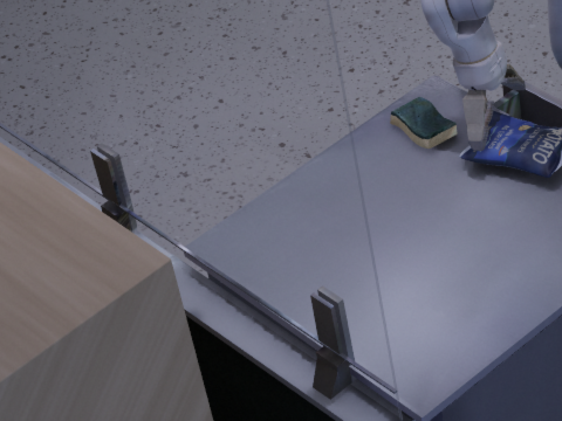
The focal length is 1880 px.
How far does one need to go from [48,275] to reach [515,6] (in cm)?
322.0

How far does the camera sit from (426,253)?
3240 mm

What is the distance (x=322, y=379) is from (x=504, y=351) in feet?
0.983

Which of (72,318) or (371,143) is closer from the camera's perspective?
(72,318)

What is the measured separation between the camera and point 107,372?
7.009 ft

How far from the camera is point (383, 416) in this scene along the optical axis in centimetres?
303.9

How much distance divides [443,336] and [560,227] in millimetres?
316

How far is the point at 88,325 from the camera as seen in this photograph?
2082mm

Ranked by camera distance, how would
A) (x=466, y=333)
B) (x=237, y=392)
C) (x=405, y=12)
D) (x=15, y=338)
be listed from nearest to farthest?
(x=15, y=338) < (x=466, y=333) < (x=237, y=392) < (x=405, y=12)

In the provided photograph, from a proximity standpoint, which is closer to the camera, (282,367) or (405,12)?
(282,367)

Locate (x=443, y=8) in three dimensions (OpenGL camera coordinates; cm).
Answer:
(27.6, 34.4, -319.9)

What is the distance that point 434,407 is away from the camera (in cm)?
297.4

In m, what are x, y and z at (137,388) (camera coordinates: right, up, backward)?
(-0.167, -0.207, -2.185)

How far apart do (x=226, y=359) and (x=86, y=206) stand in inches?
44.74

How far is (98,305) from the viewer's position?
2.090m

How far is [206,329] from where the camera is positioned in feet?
10.743

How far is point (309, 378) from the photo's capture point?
10.260 ft

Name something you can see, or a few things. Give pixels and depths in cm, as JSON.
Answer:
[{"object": "chip bag", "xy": [513, 138], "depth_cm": 336.1}]
